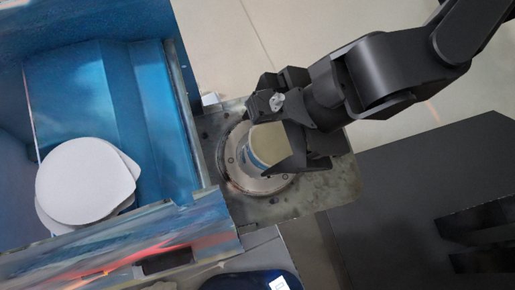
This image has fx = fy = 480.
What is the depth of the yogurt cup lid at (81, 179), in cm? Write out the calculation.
Real size ~ 7.5 cm
Opposite edges: (41, 207), (118, 155)
Size in pixels = sqrt((118 - 41)**2 + (207 - 155)**2) = 93 px
Depth = focal length * real size / size in pixels = 480 * 7.5 / 93 = 38.7 cm
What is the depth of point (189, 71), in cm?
56.9
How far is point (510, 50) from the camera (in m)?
1.67
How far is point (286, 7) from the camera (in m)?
1.72
